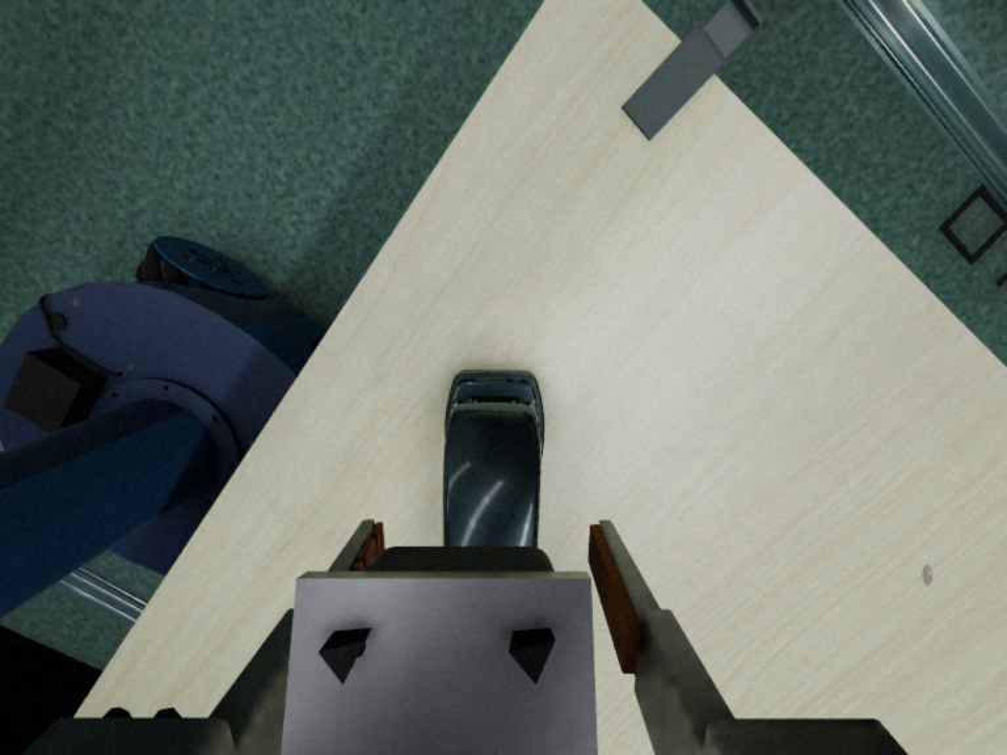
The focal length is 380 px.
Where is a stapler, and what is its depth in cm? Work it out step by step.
Pixel: (484, 416)
Opposite edges: (443, 457), (541, 458)
Span in pixels = √((541 − 443)² + (458 − 457)²) = 98 px
Actual span ≈ 4.2 cm
Distance = focal length × actual span / span in pixels = 380 × 4.2 / 98 = 16.3 cm
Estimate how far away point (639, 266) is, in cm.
19.2
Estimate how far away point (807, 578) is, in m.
0.24
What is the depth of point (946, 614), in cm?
24.4
